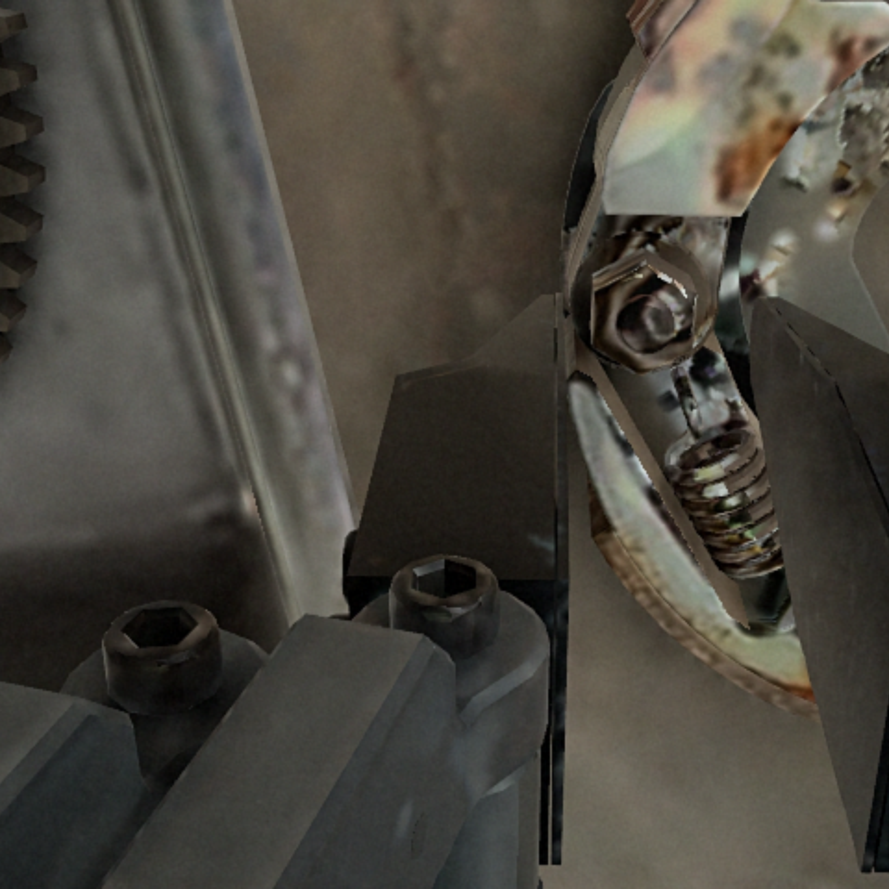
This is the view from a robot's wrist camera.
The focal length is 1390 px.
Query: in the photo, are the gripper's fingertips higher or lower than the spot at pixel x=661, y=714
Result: higher
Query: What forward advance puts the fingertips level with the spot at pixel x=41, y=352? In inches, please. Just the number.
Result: 1.1
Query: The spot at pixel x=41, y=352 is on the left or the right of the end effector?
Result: left
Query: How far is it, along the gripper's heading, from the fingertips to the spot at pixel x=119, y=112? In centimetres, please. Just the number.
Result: 3.1
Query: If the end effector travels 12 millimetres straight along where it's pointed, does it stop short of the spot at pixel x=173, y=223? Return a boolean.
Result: true
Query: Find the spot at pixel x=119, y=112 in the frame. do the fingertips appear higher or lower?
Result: lower
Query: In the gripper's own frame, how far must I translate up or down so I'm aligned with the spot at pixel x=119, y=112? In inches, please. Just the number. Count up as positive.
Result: 0.5
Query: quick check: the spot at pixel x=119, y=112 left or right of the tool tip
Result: left
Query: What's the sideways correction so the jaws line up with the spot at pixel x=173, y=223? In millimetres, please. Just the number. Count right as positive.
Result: -53
